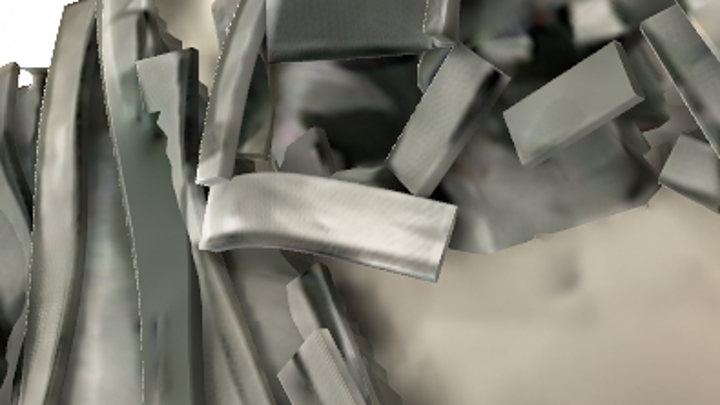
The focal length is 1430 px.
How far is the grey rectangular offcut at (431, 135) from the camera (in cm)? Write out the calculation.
Physical size ≈ 5.3 cm
Opposite edges: (401, 180), (484, 59)
Apparent size = √((484 − 401)² + (180 − 59)²) = 147 px
Distance from the camera = focal length × physical size / apparent size = 1430 × 5.3 / 147 = 51.6 cm
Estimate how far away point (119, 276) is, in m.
0.642
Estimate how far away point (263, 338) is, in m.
0.548
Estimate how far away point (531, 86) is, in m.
0.501
